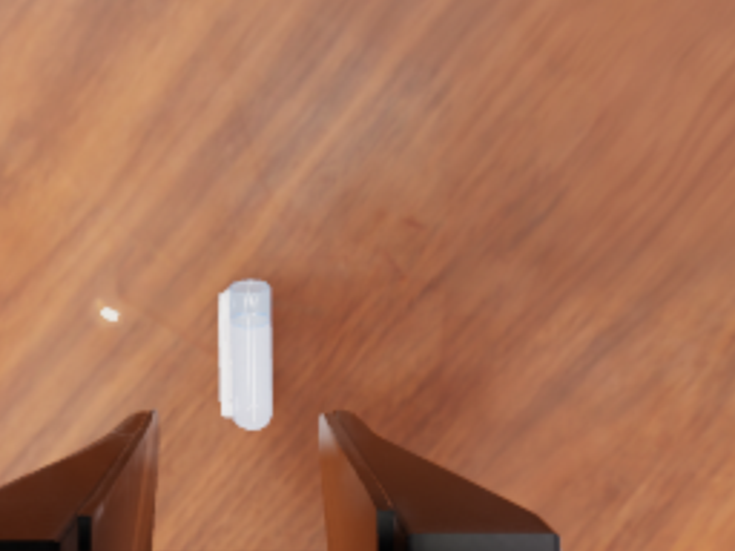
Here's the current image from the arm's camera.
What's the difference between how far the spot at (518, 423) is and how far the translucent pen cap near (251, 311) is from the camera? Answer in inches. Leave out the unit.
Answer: 1.4
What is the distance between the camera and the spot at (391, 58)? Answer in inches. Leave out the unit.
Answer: 8.6
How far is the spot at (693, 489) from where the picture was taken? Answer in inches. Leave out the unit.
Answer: 10.8
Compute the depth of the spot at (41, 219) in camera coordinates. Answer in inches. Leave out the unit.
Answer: 8.6
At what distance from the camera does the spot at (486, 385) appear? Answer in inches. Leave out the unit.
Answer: 10.0
